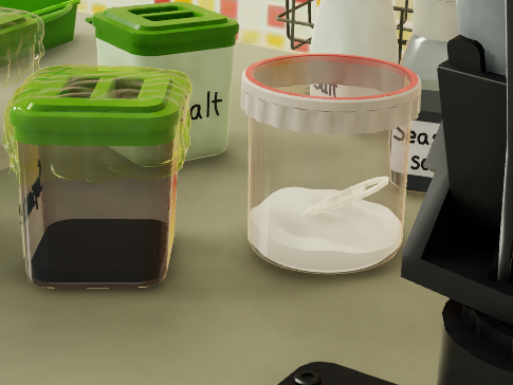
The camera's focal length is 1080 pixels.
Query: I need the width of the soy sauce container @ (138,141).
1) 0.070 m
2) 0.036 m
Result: 1) 0.070 m
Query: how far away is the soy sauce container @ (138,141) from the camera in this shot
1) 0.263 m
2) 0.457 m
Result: 2) 0.457 m
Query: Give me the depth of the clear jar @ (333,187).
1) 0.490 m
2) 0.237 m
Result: 1) 0.490 m
